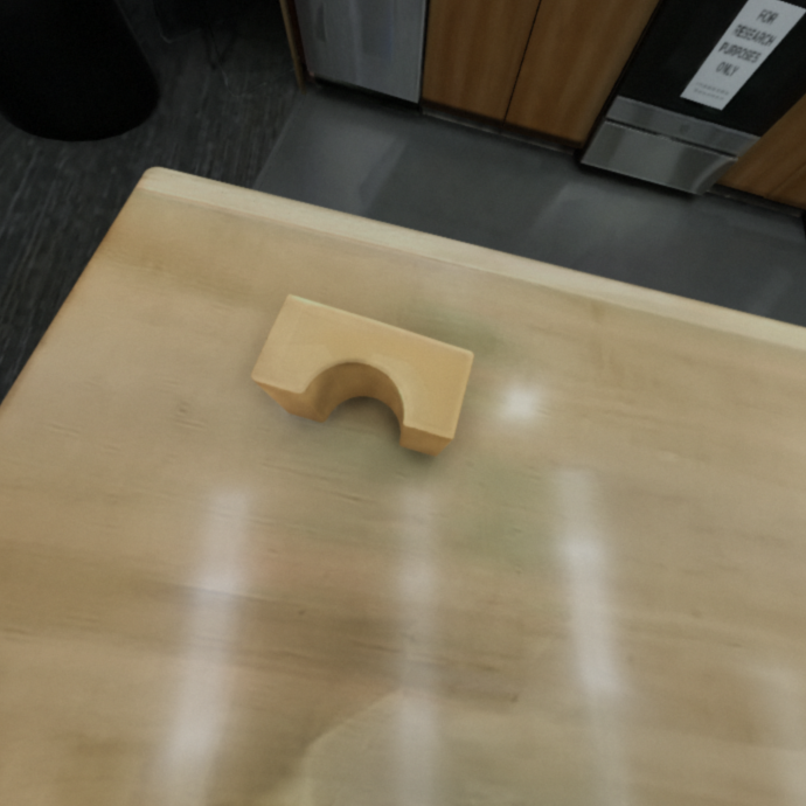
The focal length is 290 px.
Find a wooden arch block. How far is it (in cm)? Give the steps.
Location: (363, 358)
Endpoints: (263, 345), (461, 405)
Size in pixels = √((461 - 263)² + (405 - 345)²) = 207 px
True size ≈ 7.5 cm
Distance = focal length · true size / size in pixels = 290 · 7.5 / 207 = 10.5 cm
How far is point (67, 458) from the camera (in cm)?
12.1
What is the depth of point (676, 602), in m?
0.134
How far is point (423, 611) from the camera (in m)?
0.121
